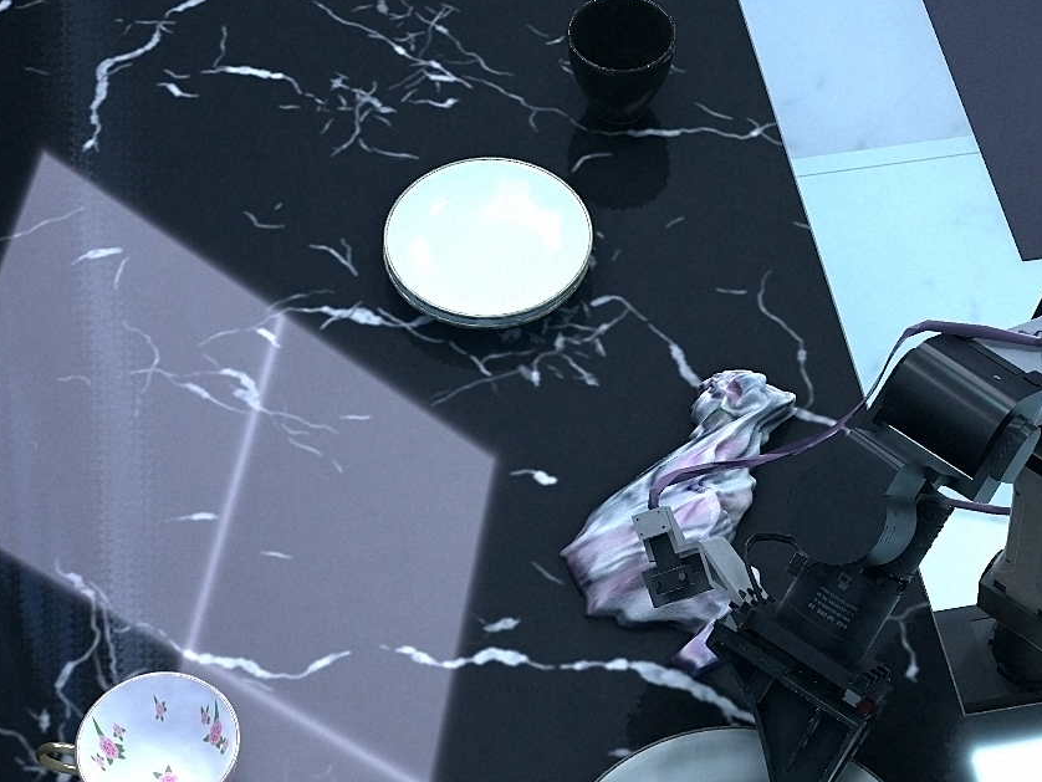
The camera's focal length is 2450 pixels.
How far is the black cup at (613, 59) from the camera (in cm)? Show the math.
Actual size ≈ 7.3 cm
Opposite edges: (569, 59), (672, 59)
Size in the image = 672 - 569 = 103 px
Depth = focal length * actual size / size in the image = 2450 * 7.3 / 103 = 173.6 cm
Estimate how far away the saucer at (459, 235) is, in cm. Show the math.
Actual size ≈ 14.4 cm
Opposite edges: (383, 238), (592, 238)
Size in the image = 592 - 383 = 209 px
Depth = focal length * actual size / size in the image = 2450 * 14.4 / 209 = 168.8 cm
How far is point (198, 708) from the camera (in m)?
1.452
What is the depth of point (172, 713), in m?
1.458
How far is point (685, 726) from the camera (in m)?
1.491
